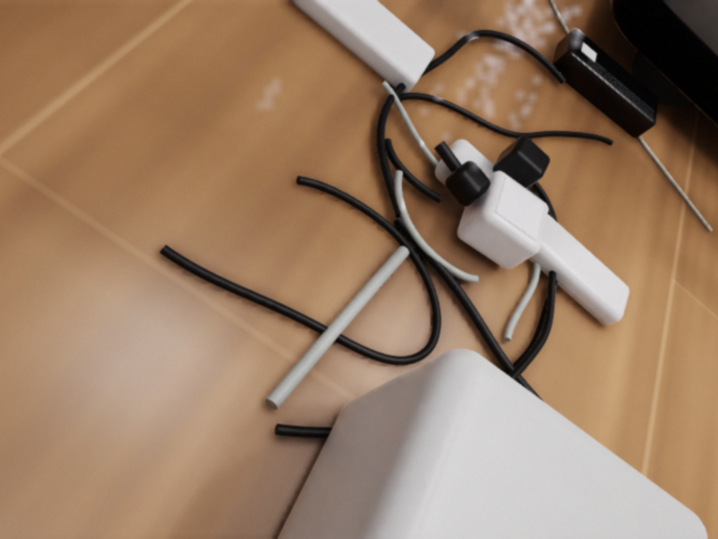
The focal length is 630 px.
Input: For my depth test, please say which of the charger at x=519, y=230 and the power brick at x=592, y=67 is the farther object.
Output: power brick
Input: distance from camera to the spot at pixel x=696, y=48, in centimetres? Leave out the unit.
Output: 77.9
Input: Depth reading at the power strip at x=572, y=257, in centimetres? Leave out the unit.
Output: 62.7
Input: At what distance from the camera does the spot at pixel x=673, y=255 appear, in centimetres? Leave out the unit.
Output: 76.5
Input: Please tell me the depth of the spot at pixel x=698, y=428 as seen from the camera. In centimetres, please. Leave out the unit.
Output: 65.9
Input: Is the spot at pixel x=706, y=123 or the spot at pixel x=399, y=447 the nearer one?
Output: spot at pixel x=399, y=447
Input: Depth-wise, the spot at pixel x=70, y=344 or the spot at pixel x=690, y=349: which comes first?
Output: spot at pixel x=70, y=344
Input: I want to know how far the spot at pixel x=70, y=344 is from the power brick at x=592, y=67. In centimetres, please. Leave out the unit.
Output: 67.1
